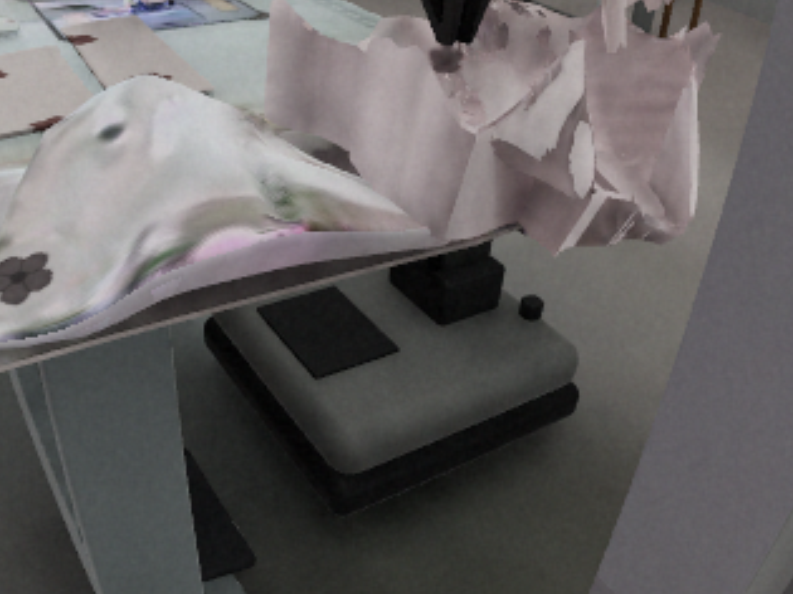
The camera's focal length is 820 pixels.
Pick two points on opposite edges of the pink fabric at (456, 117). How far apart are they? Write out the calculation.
True size: about 21.9 cm
Endpoints: (264, 98), (699, 143)
Size in pixels = sqrt((699 - 264)^2 + (143 - 98)^2) = 437 px
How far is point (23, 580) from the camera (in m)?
1.032
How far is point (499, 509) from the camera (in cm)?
127.3
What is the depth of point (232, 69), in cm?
54.6
